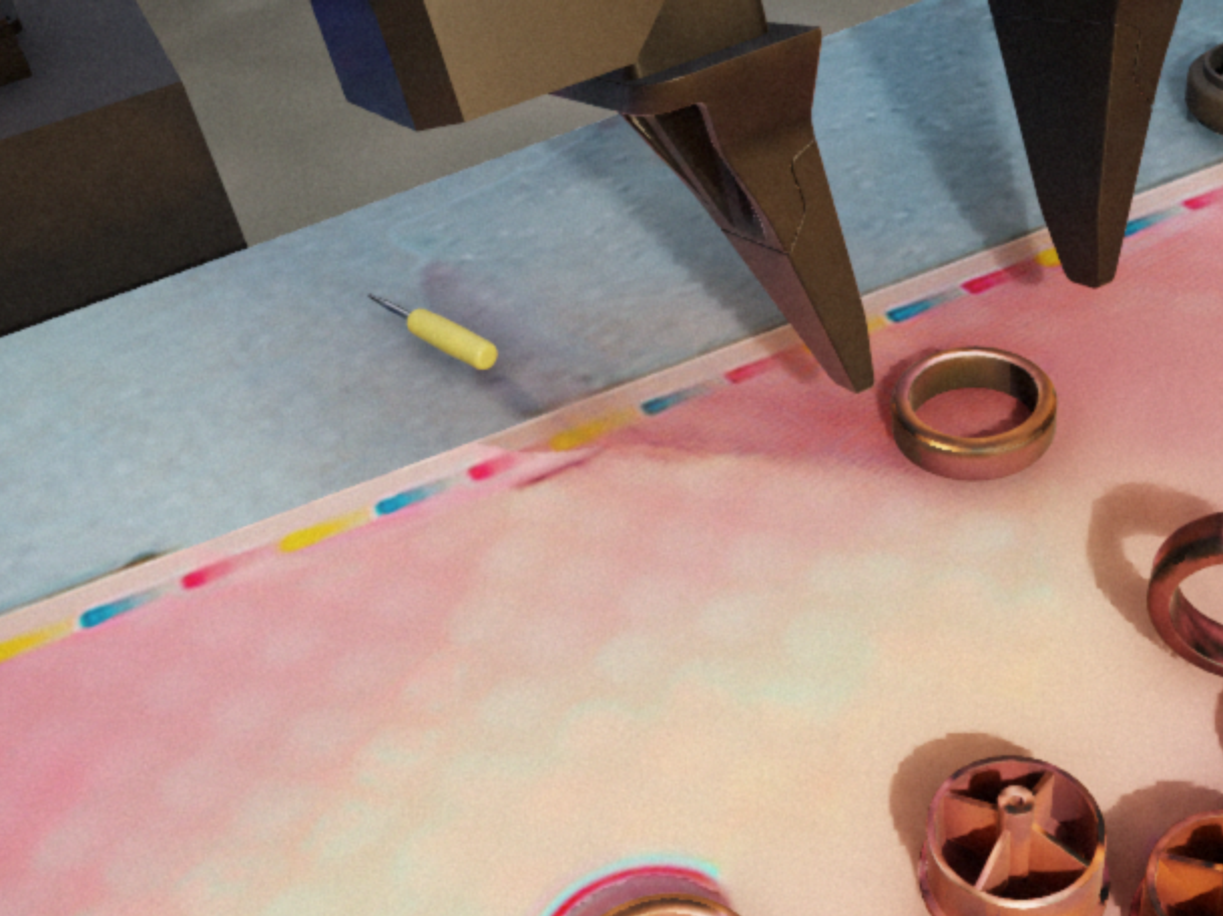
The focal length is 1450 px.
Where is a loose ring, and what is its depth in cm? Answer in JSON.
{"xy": [993, 376], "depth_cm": 30.1}
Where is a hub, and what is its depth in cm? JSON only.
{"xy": [1021, 836], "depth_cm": 20.8}
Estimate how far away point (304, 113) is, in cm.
184.0
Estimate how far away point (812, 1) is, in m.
1.912
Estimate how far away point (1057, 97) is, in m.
0.272
